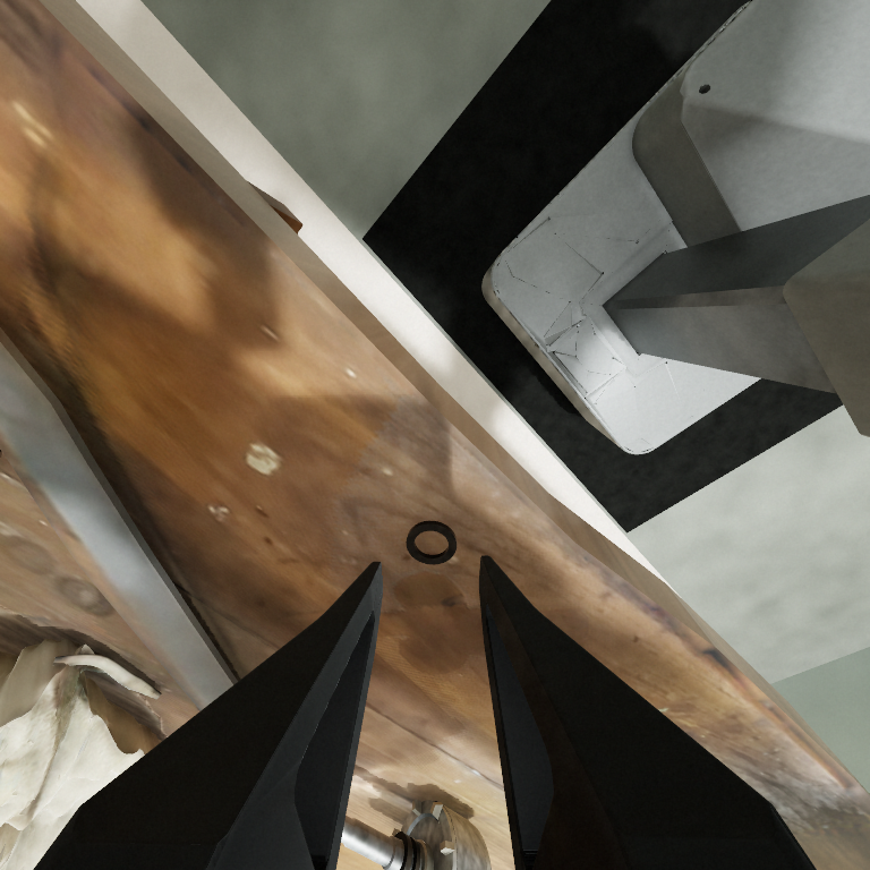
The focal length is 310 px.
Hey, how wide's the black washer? About 0.8 inches.
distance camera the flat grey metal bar Looks like 5.5 inches.
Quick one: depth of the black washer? The camera is 4.6 inches from the black washer.
